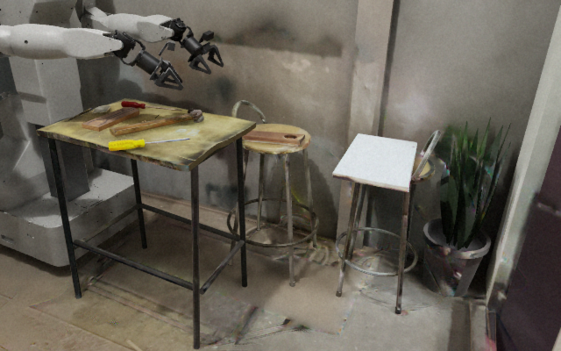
How far is the reddish brown board at x=291, y=137 from me, looking through this camera in m? A rough figure will do. Just the number.
1.8

Depth ordering question: the wooden stool at x=269, y=127 in front of the brown wooden block at x=102, y=120 relative to the camera? (Y/N)
N

Q: distance between the brown wooden block at x=102, y=120 and the wooden stool at x=269, y=127 in m? A rough figure will do. Just the number.
0.7

which is deeper the spot at pixel x=213, y=175 or the yellow handled screwdriver at x=127, y=144
spot at pixel x=213, y=175

From where this photo was taken, how far away is the spot at pixel x=454, y=316 in m? A rough figure will do. Just the number.
1.8

Which of these two is further from the camera: the spot at pixel x=379, y=47, the spot at pixel x=91, y=91?
spot at pixel x=91, y=91

The spot at pixel x=343, y=221 is how far from the camera in m? A rough figure will do. Just the number.
2.1

How far apart, point to point, are the reddish brown board at x=291, y=137 and the yellow handled screwdriver at x=127, y=144 in m? A rough figure will do. Just the number.
0.7

